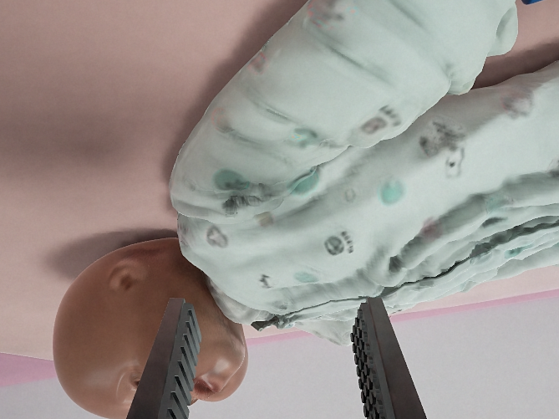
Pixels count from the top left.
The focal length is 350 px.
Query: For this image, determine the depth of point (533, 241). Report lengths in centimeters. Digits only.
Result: 18.8
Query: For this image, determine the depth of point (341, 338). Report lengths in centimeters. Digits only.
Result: 27.1
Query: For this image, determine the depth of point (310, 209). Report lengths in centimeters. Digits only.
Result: 16.3
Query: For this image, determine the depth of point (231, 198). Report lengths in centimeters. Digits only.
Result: 16.7
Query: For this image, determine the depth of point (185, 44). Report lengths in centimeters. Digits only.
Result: 12.9
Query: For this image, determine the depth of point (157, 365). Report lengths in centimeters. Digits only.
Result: 9.7
